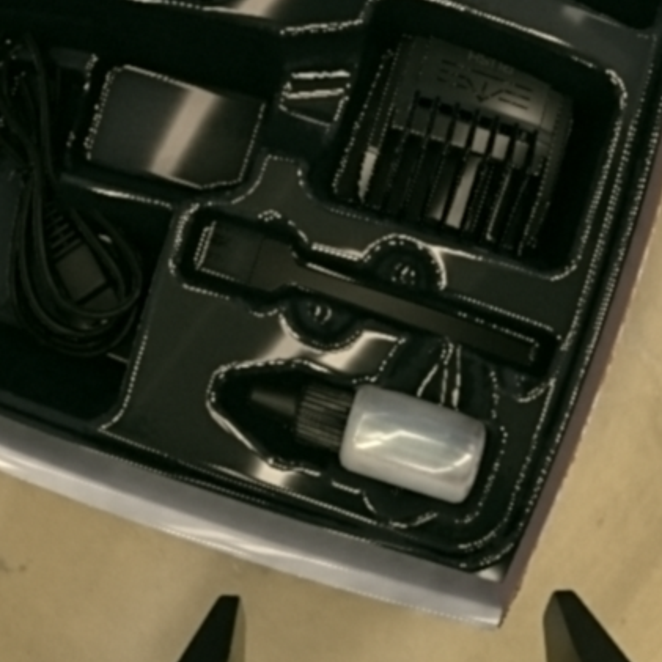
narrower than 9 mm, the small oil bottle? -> no
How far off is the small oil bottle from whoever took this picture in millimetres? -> 143
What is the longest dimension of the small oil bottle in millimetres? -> 55
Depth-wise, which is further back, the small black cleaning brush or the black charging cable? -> black charging cable
